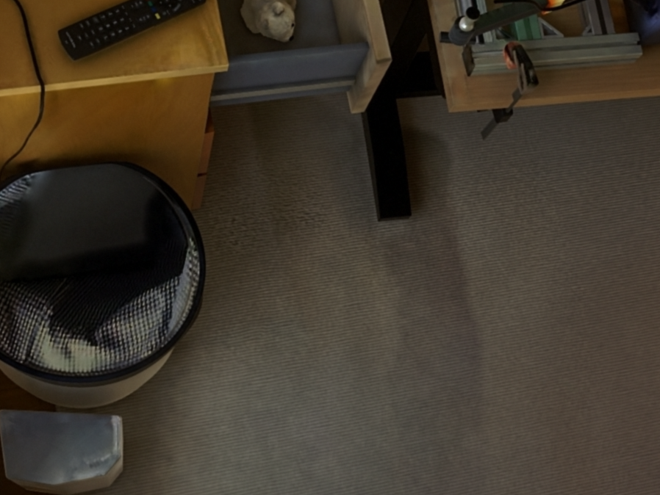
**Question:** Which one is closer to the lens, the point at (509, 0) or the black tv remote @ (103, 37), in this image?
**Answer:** the point at (509, 0)

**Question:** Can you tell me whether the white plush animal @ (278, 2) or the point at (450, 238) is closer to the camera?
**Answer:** the white plush animal @ (278, 2)

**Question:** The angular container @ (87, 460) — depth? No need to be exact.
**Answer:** 6ft

